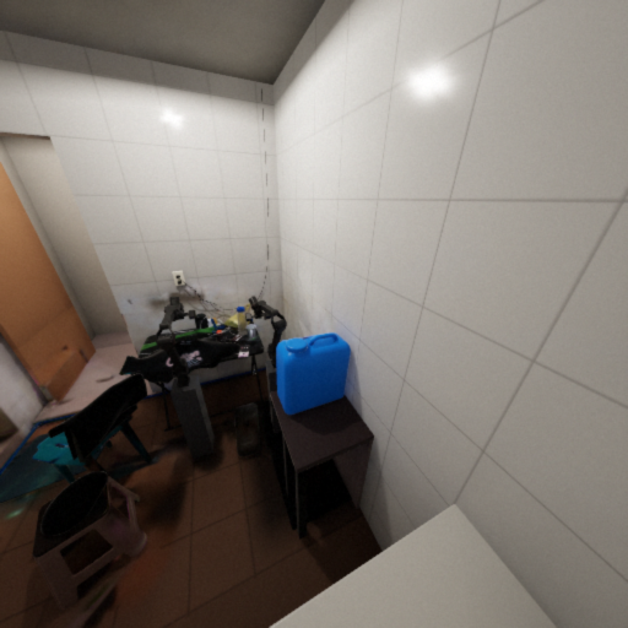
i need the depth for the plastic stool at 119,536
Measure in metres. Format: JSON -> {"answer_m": 1.144}
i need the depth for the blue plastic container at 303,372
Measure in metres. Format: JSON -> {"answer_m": 1.097}
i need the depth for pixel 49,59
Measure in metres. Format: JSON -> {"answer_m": 1.212}
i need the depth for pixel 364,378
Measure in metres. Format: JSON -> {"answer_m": 1.121}
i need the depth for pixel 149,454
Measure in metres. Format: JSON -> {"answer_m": 1.648}
